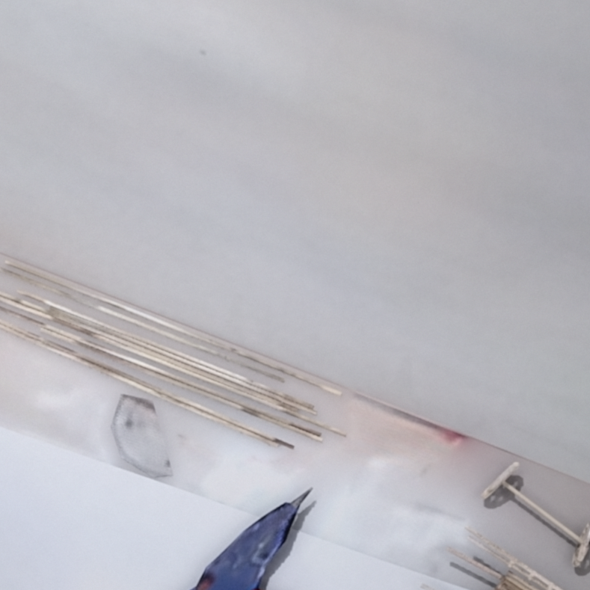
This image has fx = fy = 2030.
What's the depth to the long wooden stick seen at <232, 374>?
5.1 ft
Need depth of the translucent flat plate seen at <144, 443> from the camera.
5.0 ft
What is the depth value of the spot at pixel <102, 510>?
4.9 ft
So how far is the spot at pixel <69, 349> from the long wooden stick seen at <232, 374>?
0.4 ft
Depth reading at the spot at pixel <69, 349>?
5.1 ft
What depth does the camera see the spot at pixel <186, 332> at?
5.1 ft
